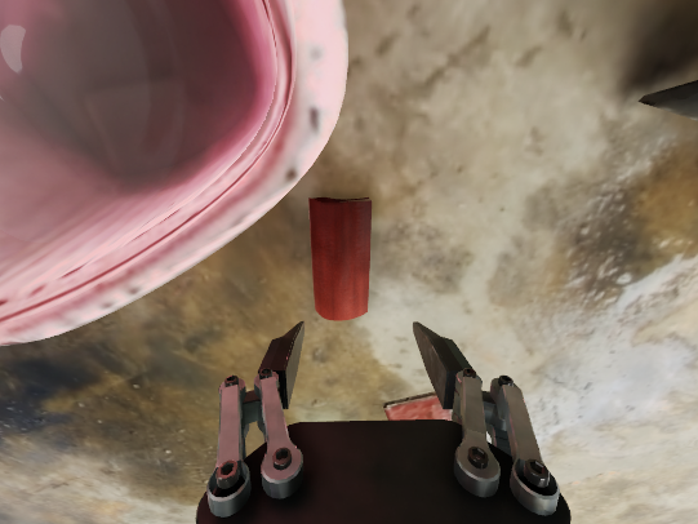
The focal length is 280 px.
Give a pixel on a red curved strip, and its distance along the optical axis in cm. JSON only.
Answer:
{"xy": [329, 253], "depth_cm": 20.4}

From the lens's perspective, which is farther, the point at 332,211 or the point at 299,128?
the point at 332,211

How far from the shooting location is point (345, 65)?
6.8cm

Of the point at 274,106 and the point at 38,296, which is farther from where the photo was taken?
the point at 38,296

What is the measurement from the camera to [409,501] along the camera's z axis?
2.88 inches

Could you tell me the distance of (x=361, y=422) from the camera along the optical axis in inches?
3.79

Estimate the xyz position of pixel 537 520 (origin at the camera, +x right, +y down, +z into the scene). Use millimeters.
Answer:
(44, 60, 69)

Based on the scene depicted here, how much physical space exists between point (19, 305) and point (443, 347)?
0.575 ft

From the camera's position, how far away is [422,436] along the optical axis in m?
0.091

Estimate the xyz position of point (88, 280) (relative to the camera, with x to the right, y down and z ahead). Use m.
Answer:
(-0.090, 0.006, 0.095)

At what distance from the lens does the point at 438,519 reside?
0.069 metres

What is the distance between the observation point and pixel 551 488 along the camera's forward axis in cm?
7.5

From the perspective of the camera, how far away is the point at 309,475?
0.260 feet

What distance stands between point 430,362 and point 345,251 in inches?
3.64

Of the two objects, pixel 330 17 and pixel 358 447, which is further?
pixel 358 447

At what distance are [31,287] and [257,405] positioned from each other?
0.319 feet

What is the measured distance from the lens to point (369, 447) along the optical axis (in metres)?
0.088
